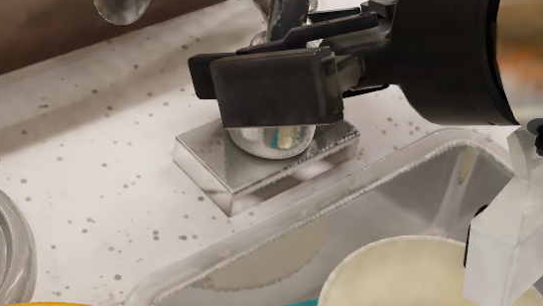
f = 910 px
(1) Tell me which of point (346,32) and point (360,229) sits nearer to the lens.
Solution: point (346,32)
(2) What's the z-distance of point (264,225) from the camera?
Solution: 46.4 centimetres
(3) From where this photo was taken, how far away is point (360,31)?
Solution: 43.0 centimetres
